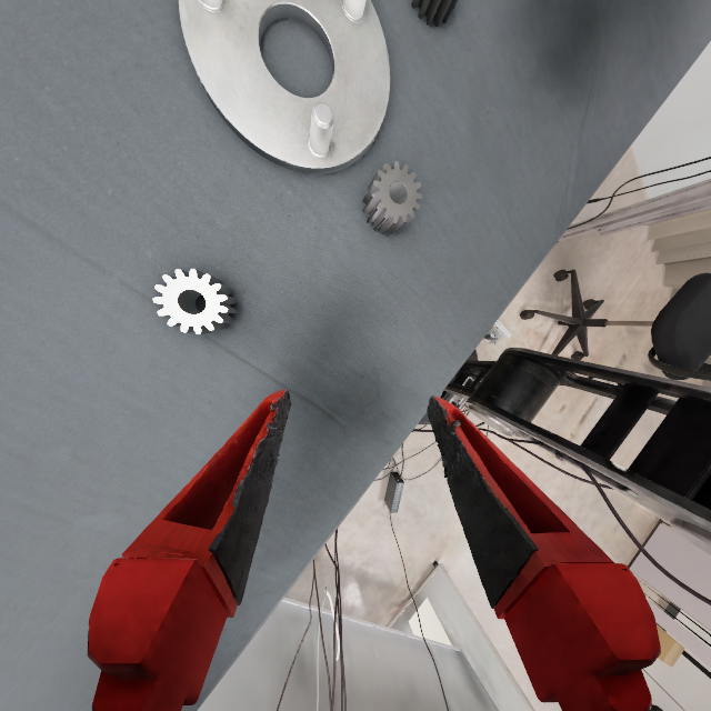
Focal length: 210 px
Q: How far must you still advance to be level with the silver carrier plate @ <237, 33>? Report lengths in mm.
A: roughly 129 millimeters
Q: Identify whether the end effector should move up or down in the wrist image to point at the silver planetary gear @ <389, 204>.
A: up
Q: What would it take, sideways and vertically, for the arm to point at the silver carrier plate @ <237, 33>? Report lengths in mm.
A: left: 79 millimeters, then up: 192 millimeters
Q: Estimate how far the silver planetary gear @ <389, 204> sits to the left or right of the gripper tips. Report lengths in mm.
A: right: 23 millimeters
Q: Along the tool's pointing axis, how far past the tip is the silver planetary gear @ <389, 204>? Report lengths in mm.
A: roughly 114 millimeters
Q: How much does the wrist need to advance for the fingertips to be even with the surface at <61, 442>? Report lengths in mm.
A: roughly 29 millimeters
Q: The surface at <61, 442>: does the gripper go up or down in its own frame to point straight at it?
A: down
